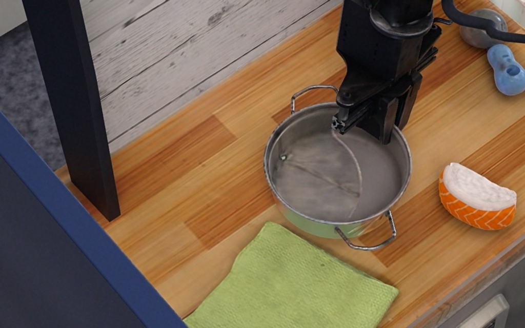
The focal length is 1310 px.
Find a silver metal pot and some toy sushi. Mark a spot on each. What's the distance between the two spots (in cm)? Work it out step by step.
Silver metal pot: at (313, 192), depth ≈ 88.1 cm
Toy sushi: at (493, 205), depth ≈ 88.2 cm
Gap across the image ≈ 12.2 cm
Depth gap = 88.2 − 88.1 = 0.1 cm
Total distance = √(gap across the image² + depth gap²) = √(12.2² + 0.1²) = 12.2 cm
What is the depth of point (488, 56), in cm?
97.6
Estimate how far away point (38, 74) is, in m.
1.670
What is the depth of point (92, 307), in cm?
62.1
